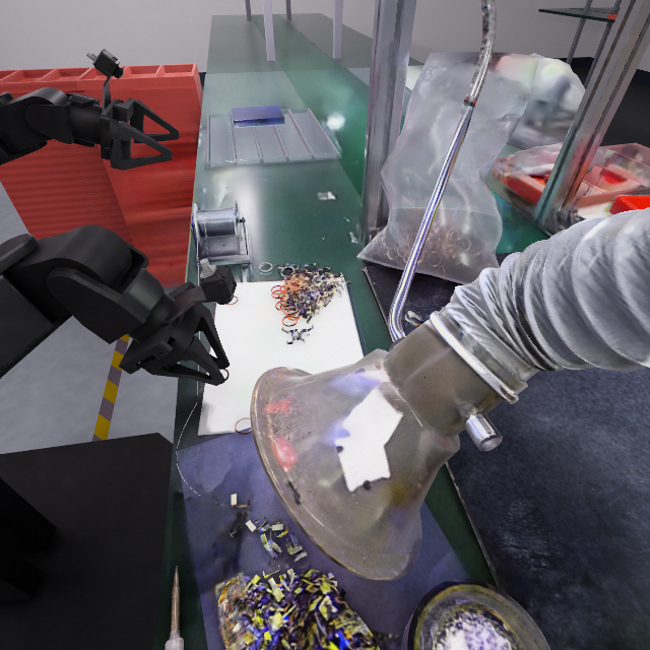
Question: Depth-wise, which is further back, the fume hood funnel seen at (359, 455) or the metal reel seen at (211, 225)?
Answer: the metal reel

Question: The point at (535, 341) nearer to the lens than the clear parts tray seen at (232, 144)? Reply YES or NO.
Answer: YES

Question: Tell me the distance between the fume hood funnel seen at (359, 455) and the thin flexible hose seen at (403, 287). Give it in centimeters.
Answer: approximately 21.7 cm

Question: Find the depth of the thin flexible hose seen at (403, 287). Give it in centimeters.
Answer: approximately 44.2 cm

